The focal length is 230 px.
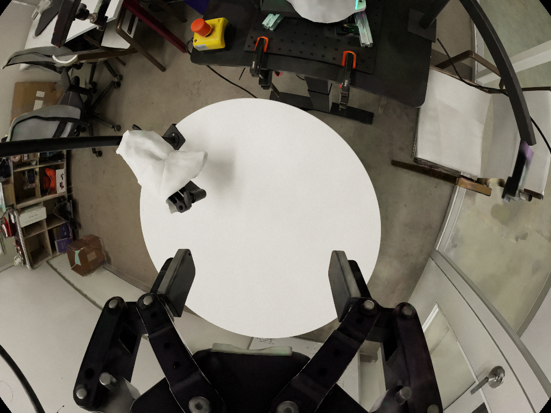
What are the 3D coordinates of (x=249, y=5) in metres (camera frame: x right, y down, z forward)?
(-0.068, -0.523, 0.436)

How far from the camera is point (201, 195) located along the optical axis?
53.3cm

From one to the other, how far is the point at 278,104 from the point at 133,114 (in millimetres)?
1514

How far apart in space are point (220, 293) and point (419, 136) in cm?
103.0

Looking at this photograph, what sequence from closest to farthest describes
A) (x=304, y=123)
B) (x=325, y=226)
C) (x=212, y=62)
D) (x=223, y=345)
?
(x=223, y=345), (x=212, y=62), (x=304, y=123), (x=325, y=226)

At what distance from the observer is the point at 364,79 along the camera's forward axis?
43.3cm

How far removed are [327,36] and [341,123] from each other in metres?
0.874

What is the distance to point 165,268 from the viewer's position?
0.379ft

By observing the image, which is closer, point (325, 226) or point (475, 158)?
point (325, 226)

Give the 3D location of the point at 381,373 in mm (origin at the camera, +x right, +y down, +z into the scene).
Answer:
(814, 1287, 1321)

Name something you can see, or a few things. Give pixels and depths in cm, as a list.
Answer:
- white towel [155,161]: 48.9 cm
- desk chair [28,122]: 78.7 cm
- yellow emergency stop box [214,39]: 42.6 cm
- black stand [41,145]: 26.3 cm

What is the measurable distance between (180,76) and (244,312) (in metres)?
1.541

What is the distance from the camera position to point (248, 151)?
0.680 m

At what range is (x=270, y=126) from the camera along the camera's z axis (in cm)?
64.9

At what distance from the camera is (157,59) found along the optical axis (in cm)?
136.2

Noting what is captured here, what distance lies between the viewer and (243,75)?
1.284 metres

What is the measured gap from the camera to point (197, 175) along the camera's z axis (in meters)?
0.577

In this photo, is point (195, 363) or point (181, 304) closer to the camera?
point (195, 363)
